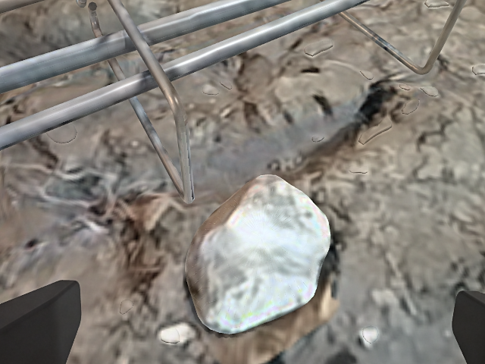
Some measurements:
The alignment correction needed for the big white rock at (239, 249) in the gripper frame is 0.01 meters left and 0.09 meters down.
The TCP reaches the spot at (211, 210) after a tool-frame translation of 0.03 meters left, 0.07 meters down and 0.30 meters forward.
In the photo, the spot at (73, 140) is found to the left of the gripper.
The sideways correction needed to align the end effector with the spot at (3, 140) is 0.10 meters left.
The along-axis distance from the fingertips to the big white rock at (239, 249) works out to 0.24 meters.
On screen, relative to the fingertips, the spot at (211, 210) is higher.
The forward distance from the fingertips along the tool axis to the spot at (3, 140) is 0.10 meters.
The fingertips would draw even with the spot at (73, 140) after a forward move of 0.34 meters.
